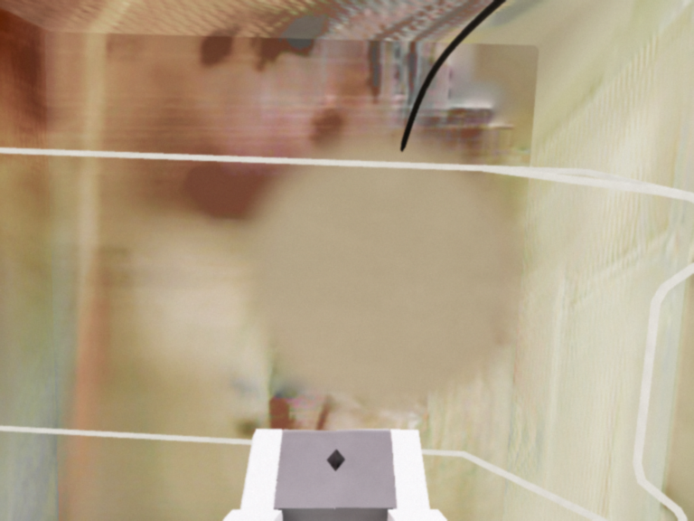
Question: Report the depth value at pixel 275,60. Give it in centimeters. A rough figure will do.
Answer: The camera is 68 centimeters from pixel 275,60.

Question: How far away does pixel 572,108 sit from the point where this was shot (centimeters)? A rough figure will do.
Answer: Close to 55 centimeters.

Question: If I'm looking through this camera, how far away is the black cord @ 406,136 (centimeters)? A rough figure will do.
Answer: Approximately 68 centimeters.

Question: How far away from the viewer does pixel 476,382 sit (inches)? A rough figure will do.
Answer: 28 inches from the camera.

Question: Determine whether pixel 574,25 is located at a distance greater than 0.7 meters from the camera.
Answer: Nope.

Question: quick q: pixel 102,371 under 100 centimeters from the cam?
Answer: Yep.

